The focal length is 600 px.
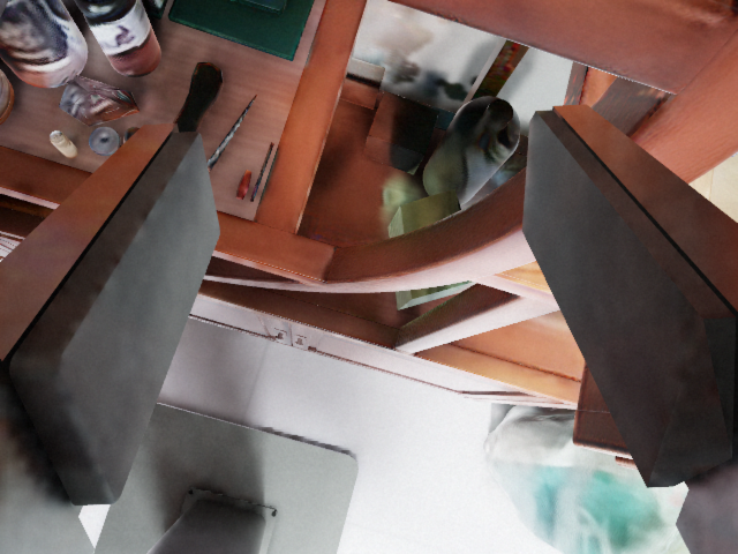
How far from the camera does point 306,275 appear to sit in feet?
1.526

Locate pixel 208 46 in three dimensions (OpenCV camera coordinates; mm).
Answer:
(-132, -189, 493)

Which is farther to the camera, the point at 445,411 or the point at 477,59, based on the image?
the point at 445,411

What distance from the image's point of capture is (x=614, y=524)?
3.051 ft

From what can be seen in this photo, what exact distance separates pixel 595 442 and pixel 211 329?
118.1 cm

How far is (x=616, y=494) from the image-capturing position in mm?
949

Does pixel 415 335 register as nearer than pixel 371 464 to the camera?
Yes

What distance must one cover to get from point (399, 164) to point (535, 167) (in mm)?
764

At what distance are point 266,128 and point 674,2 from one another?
410 millimetres

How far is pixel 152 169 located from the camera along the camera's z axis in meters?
0.062

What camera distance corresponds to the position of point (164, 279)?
0.187 feet

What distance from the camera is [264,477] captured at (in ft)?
4.231

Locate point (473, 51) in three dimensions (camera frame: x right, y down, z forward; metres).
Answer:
(0.134, -0.289, 0.768)

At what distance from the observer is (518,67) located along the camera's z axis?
774 mm

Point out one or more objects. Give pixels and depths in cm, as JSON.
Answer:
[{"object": "dark box", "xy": [392, 140], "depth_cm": 76.9}, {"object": "flat green box", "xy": [281, 40], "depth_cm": 49.3}, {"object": "thin silver rod", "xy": [210, 167], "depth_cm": 46.9}]

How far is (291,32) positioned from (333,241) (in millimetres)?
352

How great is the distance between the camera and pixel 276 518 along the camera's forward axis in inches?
49.84

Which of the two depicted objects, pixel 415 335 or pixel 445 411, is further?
pixel 445 411
